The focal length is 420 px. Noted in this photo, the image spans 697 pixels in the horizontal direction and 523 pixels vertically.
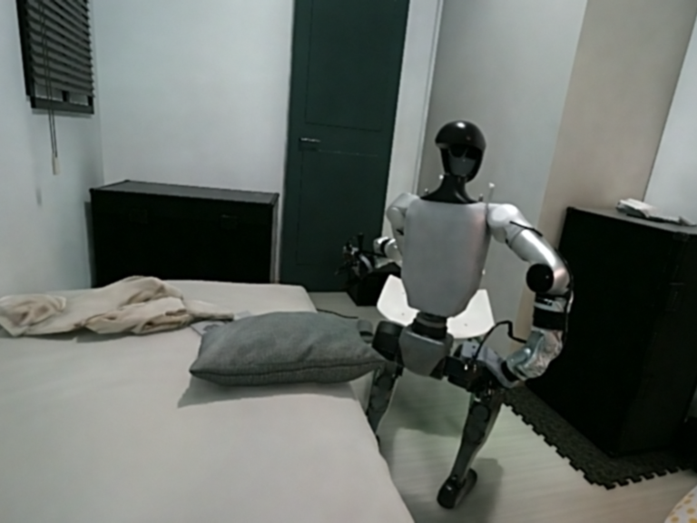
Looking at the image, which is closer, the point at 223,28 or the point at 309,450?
the point at 309,450

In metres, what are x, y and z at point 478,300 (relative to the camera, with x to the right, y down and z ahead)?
(0.543, 0.164, 1.734)

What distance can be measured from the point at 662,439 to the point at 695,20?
64.43 inches

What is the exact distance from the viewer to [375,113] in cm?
264.3

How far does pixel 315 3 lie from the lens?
2372 mm

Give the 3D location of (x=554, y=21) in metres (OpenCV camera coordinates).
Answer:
(0.824, -0.957, 1.657)

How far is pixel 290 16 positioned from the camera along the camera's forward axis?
95.62 inches

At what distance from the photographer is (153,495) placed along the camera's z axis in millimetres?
673

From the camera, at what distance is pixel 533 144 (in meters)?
1.77

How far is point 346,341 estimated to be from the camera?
99.5 cm

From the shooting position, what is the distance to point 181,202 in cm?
208.8

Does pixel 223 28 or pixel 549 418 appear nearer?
pixel 549 418

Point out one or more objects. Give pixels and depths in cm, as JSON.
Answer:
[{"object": "tall black box", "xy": [636, 399], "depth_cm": 143.2}, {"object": "beige crumpled cloth", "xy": [47, 312], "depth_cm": 126.4}, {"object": "foam mat", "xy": [554, 429], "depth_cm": 164.6}, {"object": "grey pillow", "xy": [320, 343], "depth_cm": 97.7}, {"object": "large black box", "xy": [258, 208], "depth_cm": 213.1}]

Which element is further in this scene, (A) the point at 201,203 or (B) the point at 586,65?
(A) the point at 201,203

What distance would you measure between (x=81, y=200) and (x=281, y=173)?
1.10 metres

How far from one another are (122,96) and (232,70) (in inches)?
24.07

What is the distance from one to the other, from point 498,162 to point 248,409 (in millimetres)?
1648

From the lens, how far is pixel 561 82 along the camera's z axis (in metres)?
1.62
